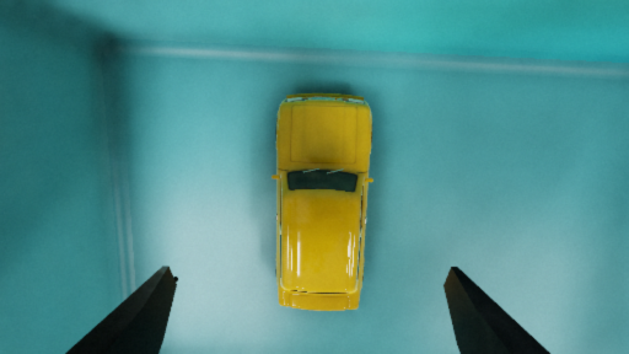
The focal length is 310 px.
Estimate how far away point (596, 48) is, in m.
0.132
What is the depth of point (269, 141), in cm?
16.1
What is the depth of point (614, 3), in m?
0.093
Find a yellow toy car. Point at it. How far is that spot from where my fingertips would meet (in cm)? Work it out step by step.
Where the fingertips would meet: at (310, 276), depth ≈ 9.6 cm
Yellow toy car: at (320, 197), depth ≈ 12.5 cm
Ahead = object depth − fingertip depth = 12.5 − 9.6 = 2.9 cm
Right of the fingertips ≈ 0.4 cm
Down from the fingertips ≈ -2.3 cm
Distance = √(ahead² + right² + down²) = √(2.9² + 0.4² + (-2.3)²) = 3.7 cm
